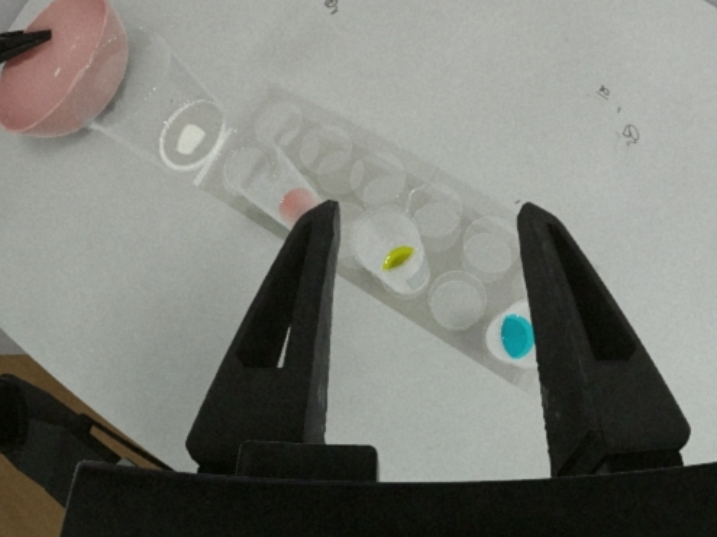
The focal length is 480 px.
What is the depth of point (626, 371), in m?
0.076
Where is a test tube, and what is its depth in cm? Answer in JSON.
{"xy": [377, 232], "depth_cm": 23.4}
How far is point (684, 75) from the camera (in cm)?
31.8
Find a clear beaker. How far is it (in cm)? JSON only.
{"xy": [167, 107], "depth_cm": 25.5}
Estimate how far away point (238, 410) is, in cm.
7.0
